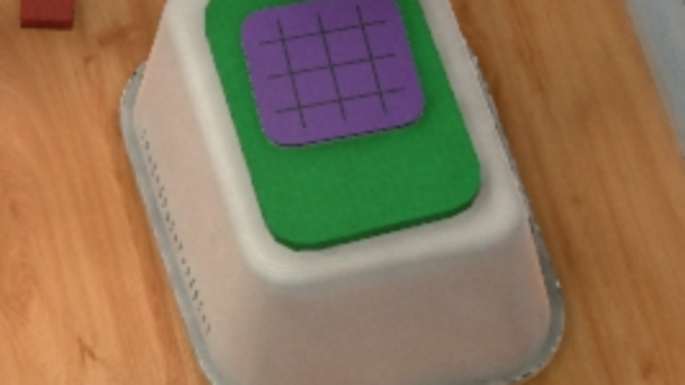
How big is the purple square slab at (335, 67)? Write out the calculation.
Actual size ≈ 12.1 cm
Opposite edges: (251, 83), (413, 54)
Size in the image = sqrt((413 - 251)^2 + (83 - 54)^2) = 165 px
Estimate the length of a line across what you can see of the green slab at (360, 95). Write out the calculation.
Actual size ≈ 16.1 cm
Opposite edges: (236, 134), (443, 69)
Size in the image = sqrt((443 - 236)^2 + (134 - 69)^2) = 217 px
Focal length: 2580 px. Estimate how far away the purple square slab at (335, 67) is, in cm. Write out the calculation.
Distance = focal length * actual size / size in the image = 2580 * 12.1 / 165 = 189.2 cm
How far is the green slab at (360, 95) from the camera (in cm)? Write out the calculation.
Distance = focal length * actual size / size in the image = 2580 * 16.1 / 217 = 191.4 cm
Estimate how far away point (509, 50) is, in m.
2.11
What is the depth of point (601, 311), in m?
1.99
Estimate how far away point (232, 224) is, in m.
1.87
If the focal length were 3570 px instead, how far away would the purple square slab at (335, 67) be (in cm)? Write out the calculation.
Distance = focal length * actual size / size in the image = 3570 * 12.1 / 165 = 261.8 cm
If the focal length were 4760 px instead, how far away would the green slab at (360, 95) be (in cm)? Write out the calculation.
Distance = focal length * actual size / size in the image = 4760 * 16.1 / 217 = 353.2 cm
